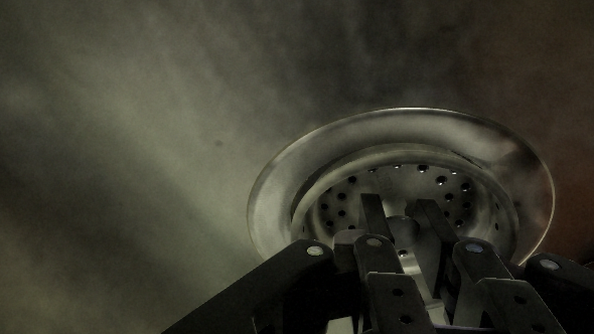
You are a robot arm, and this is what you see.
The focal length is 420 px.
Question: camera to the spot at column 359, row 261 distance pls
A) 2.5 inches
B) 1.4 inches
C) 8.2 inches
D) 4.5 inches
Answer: D

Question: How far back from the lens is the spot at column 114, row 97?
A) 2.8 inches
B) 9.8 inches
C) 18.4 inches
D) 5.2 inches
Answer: D

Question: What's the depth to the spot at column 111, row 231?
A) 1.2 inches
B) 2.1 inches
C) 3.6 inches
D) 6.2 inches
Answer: D

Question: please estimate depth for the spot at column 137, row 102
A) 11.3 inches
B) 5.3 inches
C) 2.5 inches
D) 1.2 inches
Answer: B

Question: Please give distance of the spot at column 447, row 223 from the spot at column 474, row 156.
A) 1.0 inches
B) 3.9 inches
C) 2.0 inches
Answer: A

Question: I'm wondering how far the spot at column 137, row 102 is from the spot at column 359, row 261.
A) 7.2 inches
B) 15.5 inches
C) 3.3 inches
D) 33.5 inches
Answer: C

